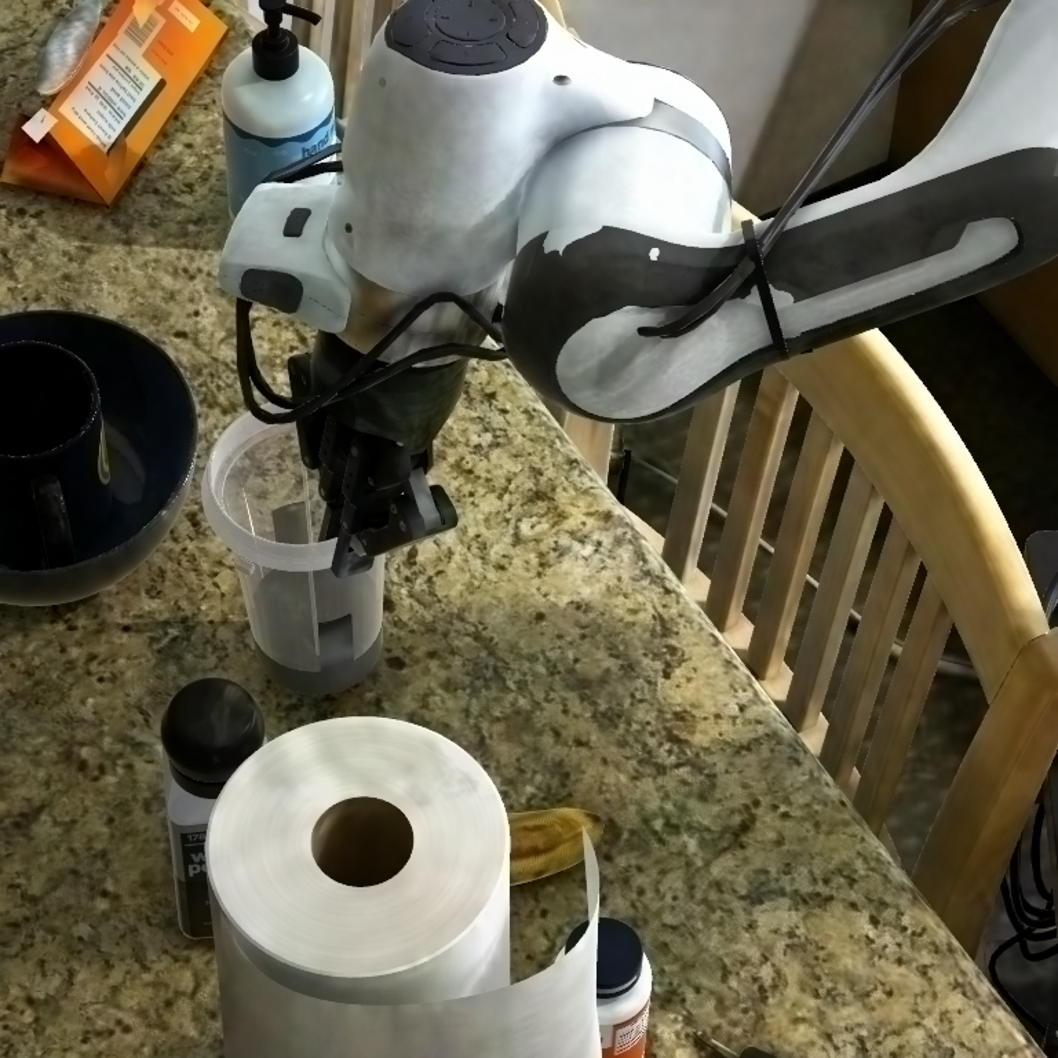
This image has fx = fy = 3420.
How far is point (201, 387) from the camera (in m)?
2.038
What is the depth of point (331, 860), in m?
1.570
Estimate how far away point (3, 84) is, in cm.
218.3
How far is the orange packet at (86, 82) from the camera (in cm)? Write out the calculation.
True size ~ 8.9 cm
Opposite edges: (42, 52), (161, 133)
Size in pixels = sqrt((161 - 42)**2 + (133 - 52)**2) = 144 px
Distance = focal length * true size / size in pixels = 3420 * 8.9 / 144 = 211.4 cm
